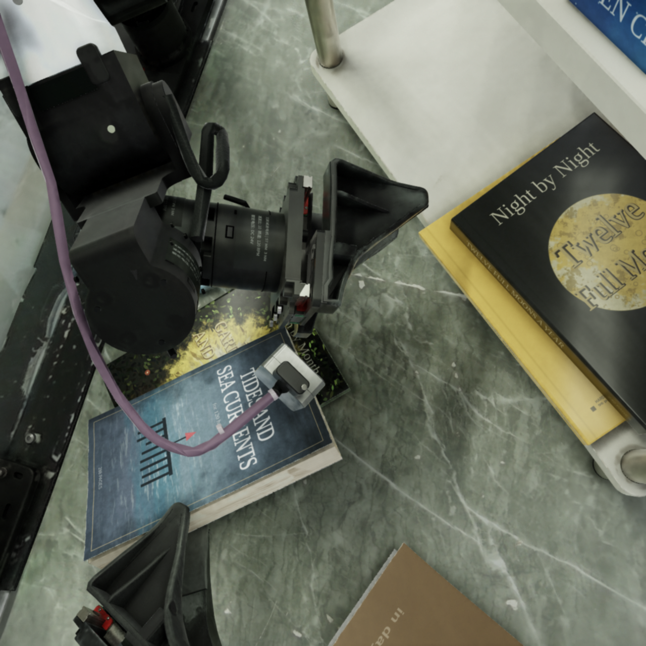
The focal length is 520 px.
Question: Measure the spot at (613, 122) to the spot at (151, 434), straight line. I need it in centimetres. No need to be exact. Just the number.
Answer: 29

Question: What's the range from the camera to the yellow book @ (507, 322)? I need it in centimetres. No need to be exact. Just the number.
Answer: 42

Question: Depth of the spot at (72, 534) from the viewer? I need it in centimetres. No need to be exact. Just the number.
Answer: 52

